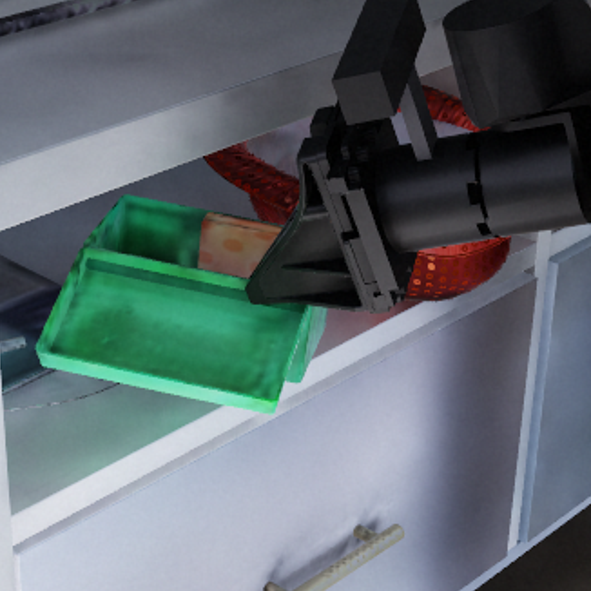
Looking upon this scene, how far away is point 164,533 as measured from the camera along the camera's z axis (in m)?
0.98

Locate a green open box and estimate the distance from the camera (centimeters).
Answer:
(162,325), 91.9 centimeters

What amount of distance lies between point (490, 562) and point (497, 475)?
3.38 inches

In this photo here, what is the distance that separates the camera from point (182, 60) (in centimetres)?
94.6

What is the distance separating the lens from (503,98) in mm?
795

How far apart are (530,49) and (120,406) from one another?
0.35 metres

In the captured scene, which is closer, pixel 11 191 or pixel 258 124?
pixel 11 191

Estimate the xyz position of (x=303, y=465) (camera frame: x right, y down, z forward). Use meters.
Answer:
(0.005, 0.113, 1.069)

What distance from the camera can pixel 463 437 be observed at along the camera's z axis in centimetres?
122.4

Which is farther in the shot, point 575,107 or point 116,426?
point 116,426

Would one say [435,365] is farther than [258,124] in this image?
Yes

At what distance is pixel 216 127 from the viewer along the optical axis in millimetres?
907

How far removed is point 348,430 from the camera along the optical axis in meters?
1.10

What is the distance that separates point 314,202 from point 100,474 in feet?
0.67

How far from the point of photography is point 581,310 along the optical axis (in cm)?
130.3

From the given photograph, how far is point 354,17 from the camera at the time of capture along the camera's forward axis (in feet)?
3.40

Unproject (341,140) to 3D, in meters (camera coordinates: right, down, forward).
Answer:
(0.024, -0.081, 0.850)

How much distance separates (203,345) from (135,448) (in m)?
0.08
